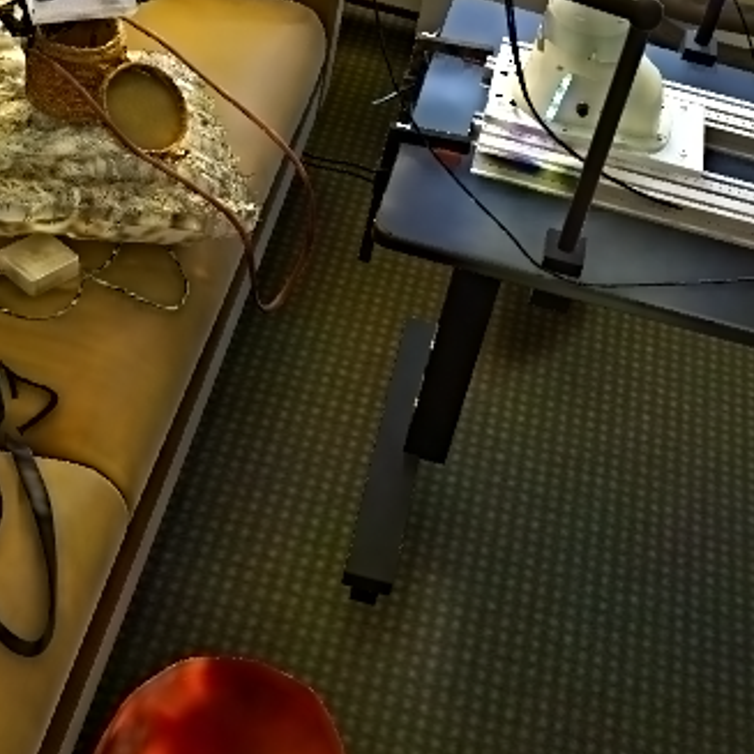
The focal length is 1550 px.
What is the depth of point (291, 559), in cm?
241.6
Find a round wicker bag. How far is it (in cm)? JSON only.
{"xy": [79, 74], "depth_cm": 205.9}
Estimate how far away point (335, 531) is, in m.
2.48
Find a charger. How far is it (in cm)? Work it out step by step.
Pixel: (44, 259)
Endpoints: (9, 278), (68, 246)
Size in the image = √((68 - 9)² + (278 - 246)²) = 67 px
Actual size ≈ 8.8 cm
Depth = focal length · actual size / size in the image = 1550 · 8.8 / 67 = 203.6 cm
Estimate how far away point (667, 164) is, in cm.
205.0
